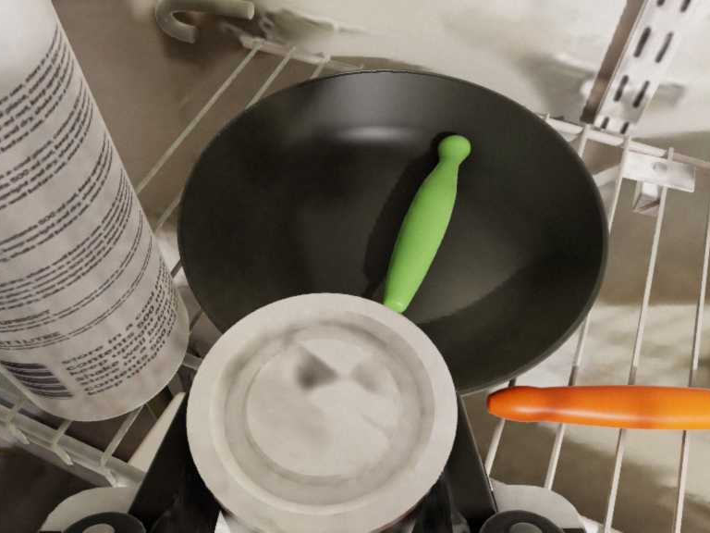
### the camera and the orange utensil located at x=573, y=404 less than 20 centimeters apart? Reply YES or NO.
NO

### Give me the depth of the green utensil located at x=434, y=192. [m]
approximately 0.309 meters

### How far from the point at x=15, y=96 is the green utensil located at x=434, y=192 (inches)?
approximately 7.9 inches

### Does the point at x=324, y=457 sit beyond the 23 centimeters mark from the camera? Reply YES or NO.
NO

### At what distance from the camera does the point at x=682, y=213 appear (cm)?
approximately 44.5 centimeters

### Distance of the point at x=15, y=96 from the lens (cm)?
approximately 15.0 centimeters

